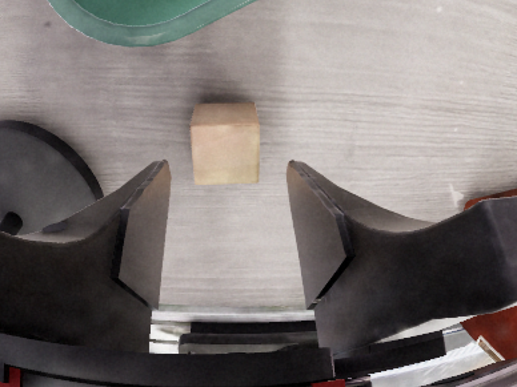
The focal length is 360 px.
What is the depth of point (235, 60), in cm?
16.7
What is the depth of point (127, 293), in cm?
9.0
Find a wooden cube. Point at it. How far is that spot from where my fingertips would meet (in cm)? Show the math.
Where the fingertips would meet: at (227, 156), depth ~ 14.2 cm
Wooden cube: at (237, 128), depth ~ 15.0 cm
Forward = object depth - fingertip depth = 15.0 - 14.2 = 0.8 cm
Right of the fingertips ~ 0.4 cm
Down from the fingertips ~ -1.2 cm
Straight-line distance = sqrt(forward**2 + right**2 + down**2) = sqrt(0.8**2 + 0.4**2 + (-1.2)**2) = 1.5 cm
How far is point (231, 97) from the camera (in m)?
0.176
